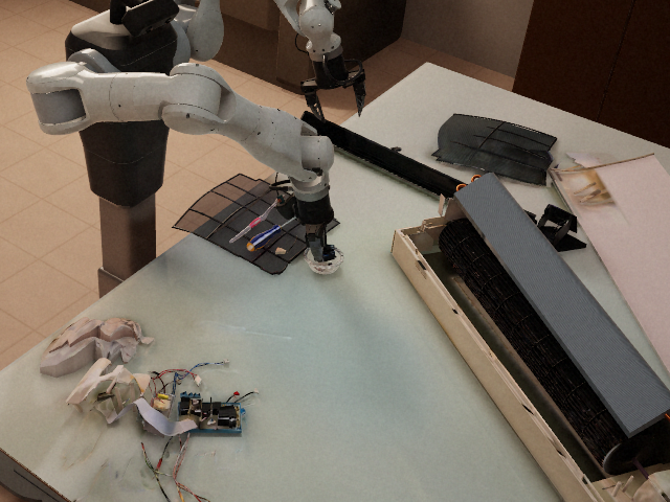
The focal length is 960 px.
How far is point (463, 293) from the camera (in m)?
2.120
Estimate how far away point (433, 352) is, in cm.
197.4
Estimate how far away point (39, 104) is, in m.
1.834
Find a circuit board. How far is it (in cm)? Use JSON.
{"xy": [229, 420], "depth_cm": 174.9}
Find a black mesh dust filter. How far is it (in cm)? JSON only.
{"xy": [528, 154], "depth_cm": 259.6}
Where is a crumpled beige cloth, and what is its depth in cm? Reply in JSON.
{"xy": [127, 334], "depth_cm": 193.2}
